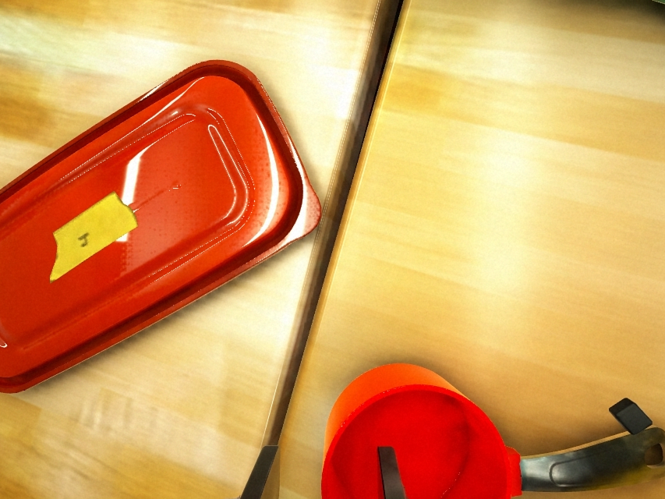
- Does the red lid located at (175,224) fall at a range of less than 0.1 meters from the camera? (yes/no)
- No.
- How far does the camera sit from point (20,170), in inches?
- Approx. 9 inches.
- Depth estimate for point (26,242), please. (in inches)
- Approx. 8 inches.
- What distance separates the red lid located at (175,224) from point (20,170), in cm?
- Approx. 13 centimeters.
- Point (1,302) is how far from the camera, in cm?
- Approx. 20 centimeters.
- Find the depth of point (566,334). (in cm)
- Approx. 15 centimeters.
